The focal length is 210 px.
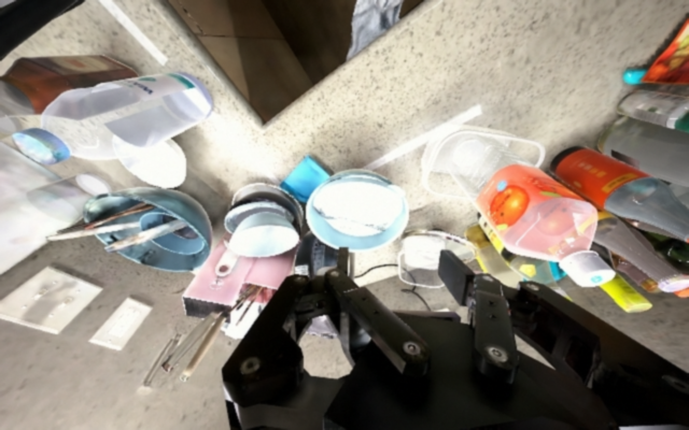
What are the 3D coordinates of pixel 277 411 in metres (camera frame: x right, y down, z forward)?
(-0.020, 0.058, 0.061)

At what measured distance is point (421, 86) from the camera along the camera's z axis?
1.223 ft

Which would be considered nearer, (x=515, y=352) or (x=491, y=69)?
(x=515, y=352)

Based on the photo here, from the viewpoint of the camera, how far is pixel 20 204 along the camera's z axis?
46.8cm

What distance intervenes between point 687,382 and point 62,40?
2.375ft

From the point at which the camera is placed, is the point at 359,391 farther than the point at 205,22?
No

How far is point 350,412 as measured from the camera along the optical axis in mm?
56

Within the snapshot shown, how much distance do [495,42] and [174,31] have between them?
513 millimetres

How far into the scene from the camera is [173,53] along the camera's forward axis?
0.356 metres

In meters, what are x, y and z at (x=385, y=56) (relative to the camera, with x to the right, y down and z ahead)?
(0.069, -0.263, 0.348)

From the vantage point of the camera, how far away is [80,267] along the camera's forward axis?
55.1cm

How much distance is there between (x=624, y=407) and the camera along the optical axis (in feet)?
0.201

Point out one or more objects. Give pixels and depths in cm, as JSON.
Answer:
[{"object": "small blue bowl", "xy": [177, 242], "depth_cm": 56.8}, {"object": "water bottle", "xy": [140, 106], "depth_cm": 26.7}, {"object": "plastic bottle", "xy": [520, 226], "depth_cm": 25.6}]

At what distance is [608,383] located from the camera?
0.064 m

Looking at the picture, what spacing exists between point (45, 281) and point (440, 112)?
3.148ft

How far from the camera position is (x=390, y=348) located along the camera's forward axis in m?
0.066

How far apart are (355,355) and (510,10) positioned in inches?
19.11

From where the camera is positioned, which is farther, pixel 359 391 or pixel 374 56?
pixel 374 56
